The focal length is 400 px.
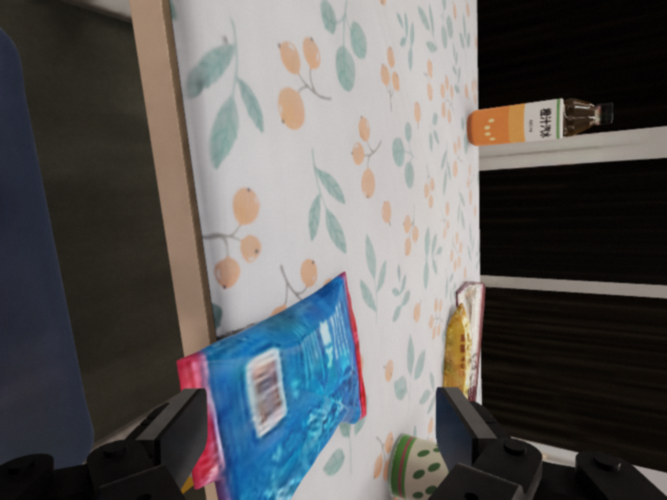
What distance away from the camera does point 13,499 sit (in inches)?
3.17

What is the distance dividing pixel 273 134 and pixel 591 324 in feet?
4.293

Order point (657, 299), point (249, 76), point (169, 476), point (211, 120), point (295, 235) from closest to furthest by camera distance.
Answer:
point (169, 476)
point (211, 120)
point (249, 76)
point (295, 235)
point (657, 299)

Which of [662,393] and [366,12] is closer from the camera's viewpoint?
[366,12]

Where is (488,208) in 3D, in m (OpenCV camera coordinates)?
(0.442, -0.118, 1.139)

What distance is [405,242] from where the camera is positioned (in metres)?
0.457

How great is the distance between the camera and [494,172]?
3.332ft

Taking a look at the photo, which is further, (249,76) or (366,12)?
(366,12)

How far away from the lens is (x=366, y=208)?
369 mm

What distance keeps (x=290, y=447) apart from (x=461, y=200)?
1.836 feet

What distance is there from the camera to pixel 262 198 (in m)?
0.244

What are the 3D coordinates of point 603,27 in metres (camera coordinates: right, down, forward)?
(0.628, -0.519, 0.930)

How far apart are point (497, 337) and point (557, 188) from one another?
21.19 inches

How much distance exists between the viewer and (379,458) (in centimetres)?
40.9

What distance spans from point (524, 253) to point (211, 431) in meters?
1.267

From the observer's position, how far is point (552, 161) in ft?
3.059

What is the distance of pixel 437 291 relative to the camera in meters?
0.575
